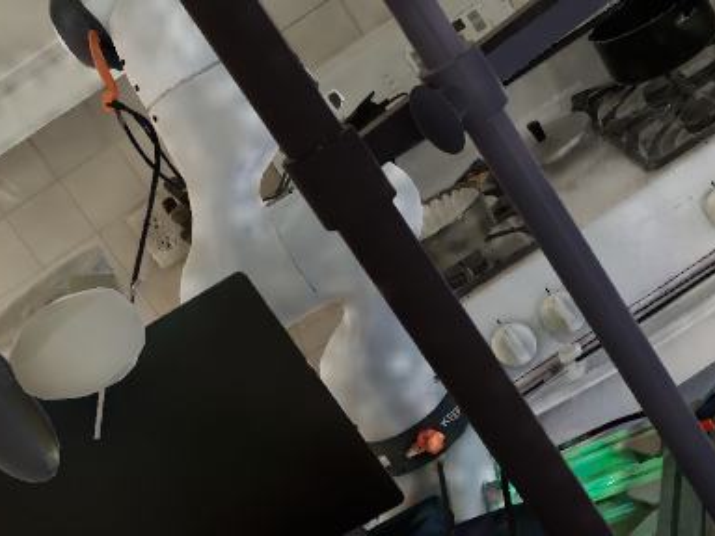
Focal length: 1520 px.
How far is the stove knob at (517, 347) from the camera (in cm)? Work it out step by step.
Physical size ≈ 5.8 cm
Edges: (499, 329), (530, 361)
Apparent size = √((530 - 499)² + (361 - 329)²) = 45 px
Distance = focal length · physical size / apparent size = 1520 · 5.8 / 45 = 195.9 cm
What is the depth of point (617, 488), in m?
1.501
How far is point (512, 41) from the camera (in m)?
1.069
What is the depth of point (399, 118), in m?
1.046
